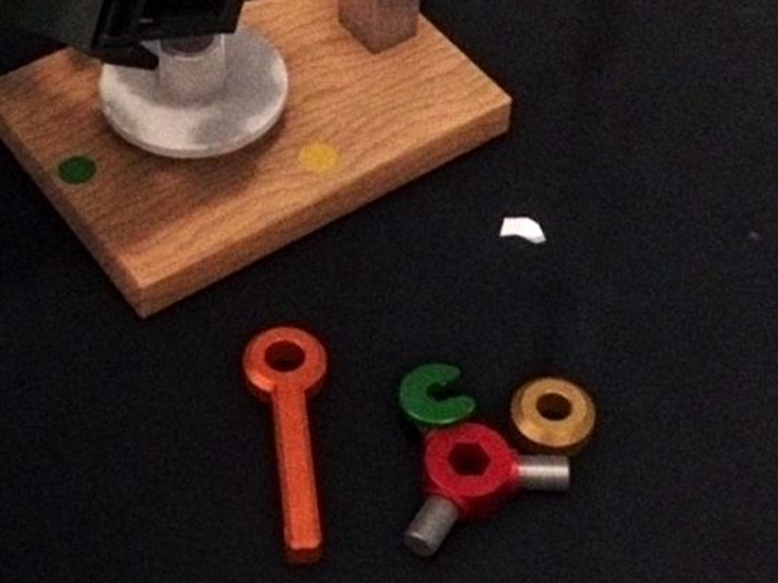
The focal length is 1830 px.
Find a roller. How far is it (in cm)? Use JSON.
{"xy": [526, 431], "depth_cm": 55.4}
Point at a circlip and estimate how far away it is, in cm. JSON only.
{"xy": [434, 376], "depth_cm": 56.2}
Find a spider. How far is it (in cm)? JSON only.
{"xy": [458, 494], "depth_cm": 53.6}
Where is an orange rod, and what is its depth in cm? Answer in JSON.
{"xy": [303, 520], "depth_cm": 53.2}
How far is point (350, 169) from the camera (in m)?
0.62
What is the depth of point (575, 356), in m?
0.58
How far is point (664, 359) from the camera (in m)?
0.58
